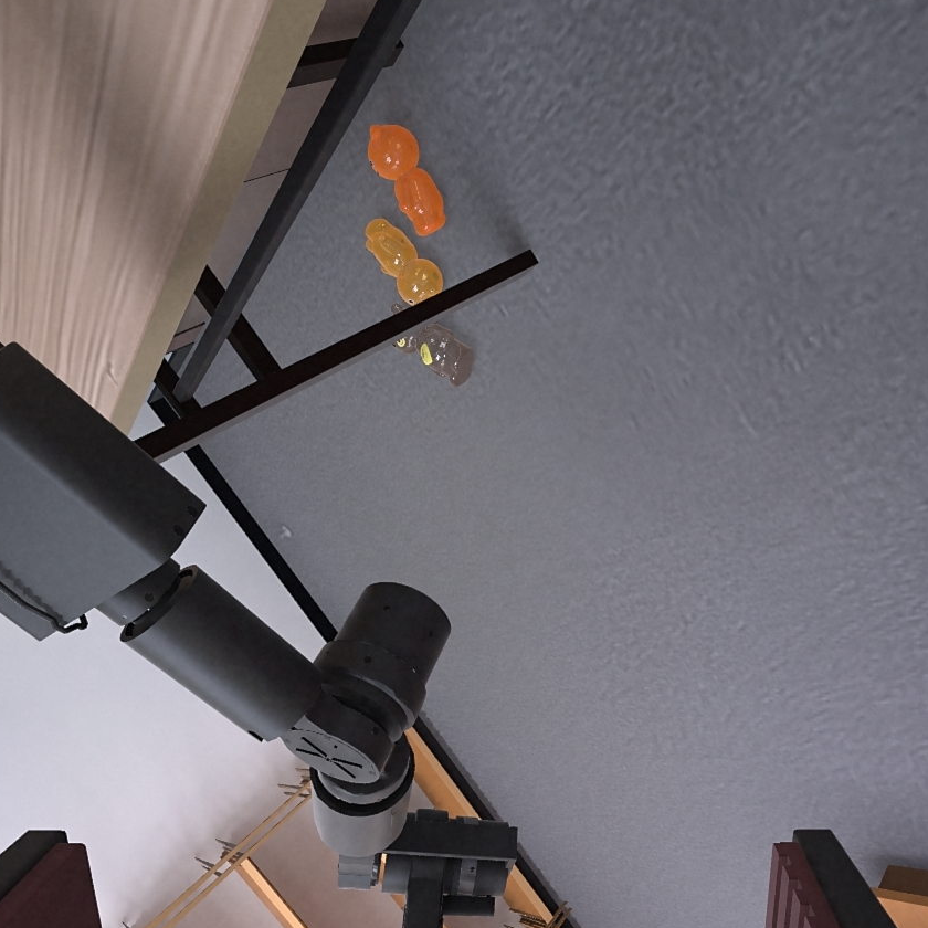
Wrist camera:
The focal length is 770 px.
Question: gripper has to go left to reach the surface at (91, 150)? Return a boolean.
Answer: true

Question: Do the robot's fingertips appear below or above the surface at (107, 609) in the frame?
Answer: below

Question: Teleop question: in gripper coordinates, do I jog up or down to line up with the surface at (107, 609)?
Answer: down

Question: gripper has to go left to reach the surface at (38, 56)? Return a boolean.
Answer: true

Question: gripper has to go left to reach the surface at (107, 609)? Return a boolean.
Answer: true

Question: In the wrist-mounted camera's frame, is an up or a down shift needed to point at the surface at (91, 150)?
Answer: up

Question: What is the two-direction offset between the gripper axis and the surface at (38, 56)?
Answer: left 8.8 inches, up 7.7 inches

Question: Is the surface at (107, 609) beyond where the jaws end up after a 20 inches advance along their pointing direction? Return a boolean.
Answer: false

